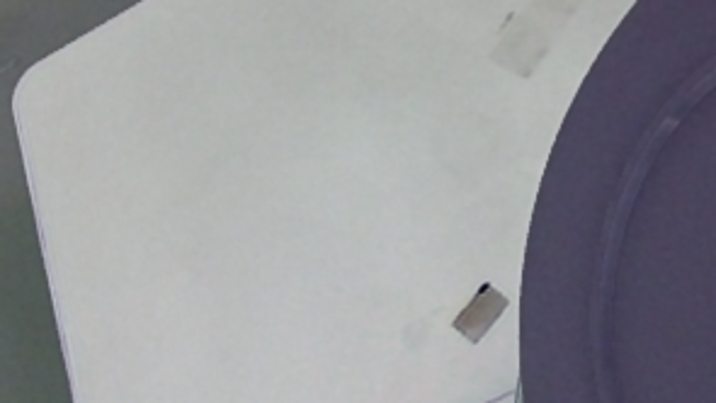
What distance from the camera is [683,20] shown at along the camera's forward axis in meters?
0.320

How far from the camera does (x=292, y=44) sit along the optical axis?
3.233 feet

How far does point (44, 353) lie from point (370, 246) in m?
1.211

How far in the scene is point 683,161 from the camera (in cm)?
31.5

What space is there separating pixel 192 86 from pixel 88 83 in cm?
8.8

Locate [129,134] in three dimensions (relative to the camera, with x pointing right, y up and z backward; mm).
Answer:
(-152, 44, -1017)

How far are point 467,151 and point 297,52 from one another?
0.149 meters

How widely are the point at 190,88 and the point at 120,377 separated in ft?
0.654

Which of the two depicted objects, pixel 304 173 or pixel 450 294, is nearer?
pixel 450 294

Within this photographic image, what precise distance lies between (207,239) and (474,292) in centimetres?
18.9

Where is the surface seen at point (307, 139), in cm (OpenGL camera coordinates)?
(-3.2, 3.8, -95.1)

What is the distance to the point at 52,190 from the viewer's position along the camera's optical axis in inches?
40.47

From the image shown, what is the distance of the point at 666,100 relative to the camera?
321 mm

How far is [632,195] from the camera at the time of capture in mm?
325

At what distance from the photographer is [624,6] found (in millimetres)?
888

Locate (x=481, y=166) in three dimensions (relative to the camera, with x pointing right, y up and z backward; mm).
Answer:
(72, 20, -888)

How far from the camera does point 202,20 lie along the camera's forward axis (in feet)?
3.372

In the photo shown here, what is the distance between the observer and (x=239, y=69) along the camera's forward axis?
99.7cm

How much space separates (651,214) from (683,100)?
0.080ft
